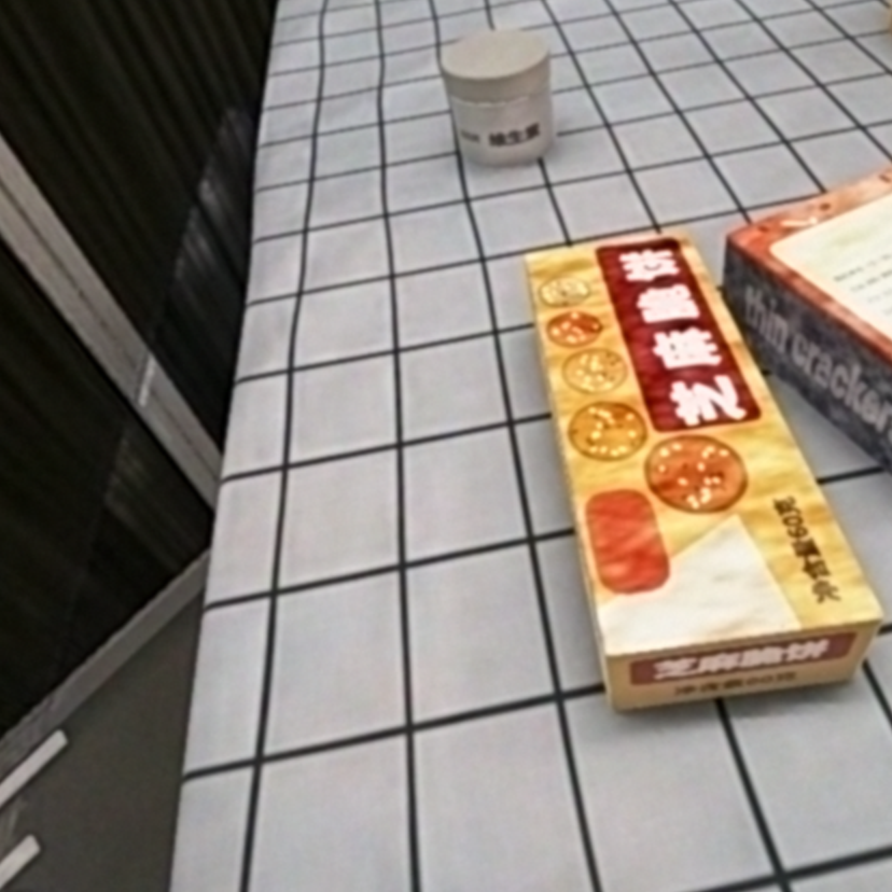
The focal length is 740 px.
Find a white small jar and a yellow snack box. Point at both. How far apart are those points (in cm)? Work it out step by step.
White small jar: at (480, 135), depth ≈ 35.7 cm
Yellow snack box: at (680, 433), depth ≈ 20.1 cm
Offset in the image plane ≈ 15.3 cm
Depth offset = 35.7 - 20.1 = 15.6 cm
Straight-line distance = √(offset in the image plane² + depth offset²) = √(15.3² + 15.6²) = 21.9 cm
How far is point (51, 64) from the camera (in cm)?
66.6
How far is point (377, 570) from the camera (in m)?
0.22
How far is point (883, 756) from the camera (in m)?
0.17
